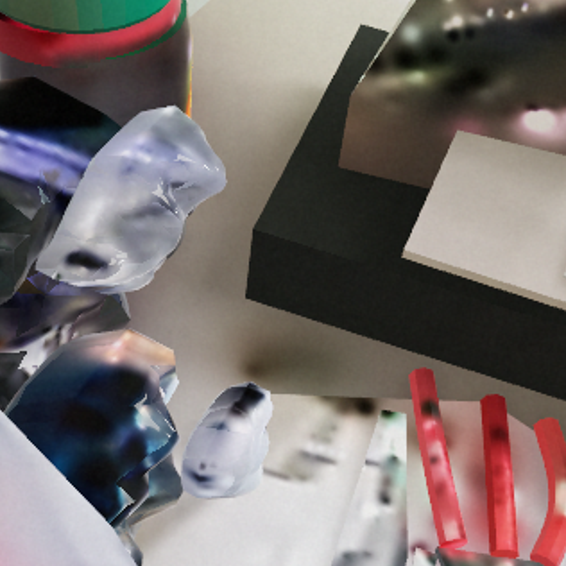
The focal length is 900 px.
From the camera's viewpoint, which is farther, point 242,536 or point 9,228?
point 242,536

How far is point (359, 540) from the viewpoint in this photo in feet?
1.368

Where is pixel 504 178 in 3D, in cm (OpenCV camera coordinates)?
(11.2, -5.3, 45.1)

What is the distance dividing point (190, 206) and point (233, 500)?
142mm

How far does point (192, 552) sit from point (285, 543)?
0.139 ft

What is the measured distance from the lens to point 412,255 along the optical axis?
0.410 metres

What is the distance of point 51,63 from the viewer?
0.402m

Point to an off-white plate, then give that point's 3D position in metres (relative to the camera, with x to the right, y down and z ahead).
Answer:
(507,231), at (0.107, -0.024, 0.425)

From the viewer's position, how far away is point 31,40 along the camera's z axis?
1.291 ft

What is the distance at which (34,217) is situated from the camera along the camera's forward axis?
0.349 m

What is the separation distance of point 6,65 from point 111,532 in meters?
0.220

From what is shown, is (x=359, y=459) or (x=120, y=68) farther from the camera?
(x=359, y=459)

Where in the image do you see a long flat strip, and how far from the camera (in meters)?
[371,565], 0.410 meters

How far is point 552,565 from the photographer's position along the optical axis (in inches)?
16.30

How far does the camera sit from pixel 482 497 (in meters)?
0.445

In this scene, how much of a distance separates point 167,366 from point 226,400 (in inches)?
1.14

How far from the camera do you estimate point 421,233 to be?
41.8 centimetres

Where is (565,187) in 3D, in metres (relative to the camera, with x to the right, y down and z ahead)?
(0.144, -0.049, 0.452)
